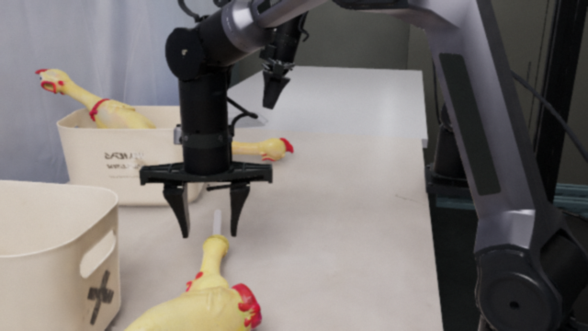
The point at (318, 205) is at a depth of 97 centimetres.
Taking depth into account, the point at (37, 72) and the yellow rubber chicken at (275, 149) are 50 centimetres apart.
From the viewpoint of this photo, the yellow rubber chicken at (275, 149) is 117 centimetres away.
The point at (522, 313) sits 39 centimetres from the camera.
Of the point at (512, 114) and the point at (285, 167), the camera is closer to the point at (512, 114).
Between the point at (265, 311) and the point at (37, 72), the greater distance from the camera belongs to the point at (37, 72).
The point at (215, 95) has a depth from the camera of 62 centimetres.
